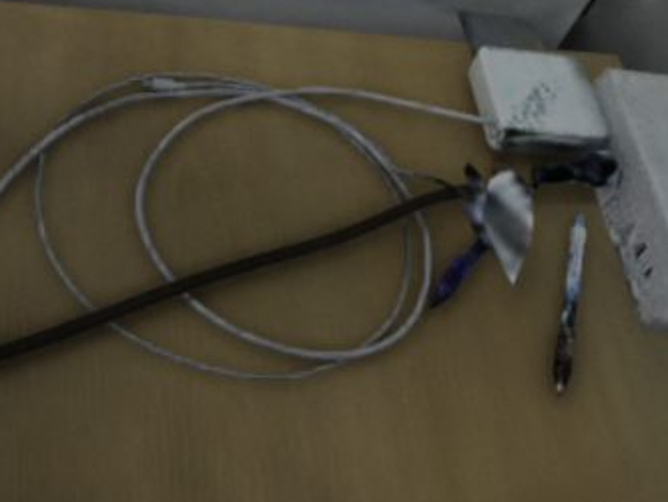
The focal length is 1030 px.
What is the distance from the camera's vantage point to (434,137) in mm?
701

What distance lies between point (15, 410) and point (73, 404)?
2.8cm

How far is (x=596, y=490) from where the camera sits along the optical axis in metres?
0.587

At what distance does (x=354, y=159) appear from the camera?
26.27 inches

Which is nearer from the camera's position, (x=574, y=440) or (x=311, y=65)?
(x=574, y=440)

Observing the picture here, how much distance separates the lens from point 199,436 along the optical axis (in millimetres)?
530

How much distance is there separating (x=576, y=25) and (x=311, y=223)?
52.1 centimetres

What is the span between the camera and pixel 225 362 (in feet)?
1.831

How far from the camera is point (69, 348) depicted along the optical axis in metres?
0.534

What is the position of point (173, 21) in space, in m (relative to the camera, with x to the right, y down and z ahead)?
(-0.108, -0.155, 0.685)

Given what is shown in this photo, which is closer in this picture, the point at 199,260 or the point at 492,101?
the point at 199,260

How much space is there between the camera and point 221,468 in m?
0.525

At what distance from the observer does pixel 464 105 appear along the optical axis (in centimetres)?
72.9

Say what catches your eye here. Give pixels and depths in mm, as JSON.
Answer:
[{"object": "black cord", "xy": [295, 249], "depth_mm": 597}, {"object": "pen", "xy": [564, 372], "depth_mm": 613}, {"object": "white charger", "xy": [564, 103], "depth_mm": 708}, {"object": "thin white cable", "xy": [153, 85], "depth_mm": 638}]

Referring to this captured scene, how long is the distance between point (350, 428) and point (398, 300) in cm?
9.2

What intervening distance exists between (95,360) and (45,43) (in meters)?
0.222

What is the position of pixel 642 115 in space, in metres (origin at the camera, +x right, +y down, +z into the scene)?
(0.209, -0.092, 0.692)

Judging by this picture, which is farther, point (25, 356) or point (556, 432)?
point (556, 432)
